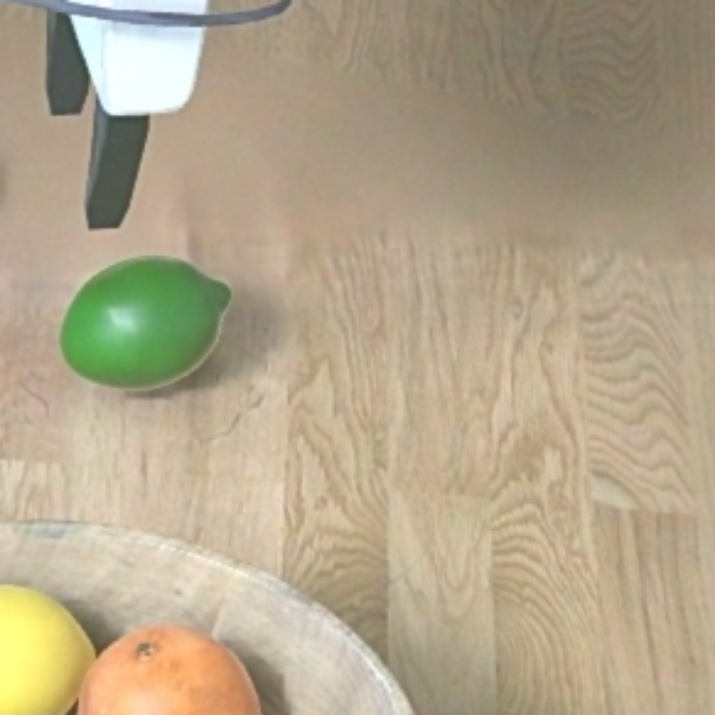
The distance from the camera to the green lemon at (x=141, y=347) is 1.9 meters.
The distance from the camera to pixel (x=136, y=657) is 1.6 meters.
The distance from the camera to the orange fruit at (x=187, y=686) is 1.6 meters.
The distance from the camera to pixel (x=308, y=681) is 1.6 meters.
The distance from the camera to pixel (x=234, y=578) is 1.6 meters.
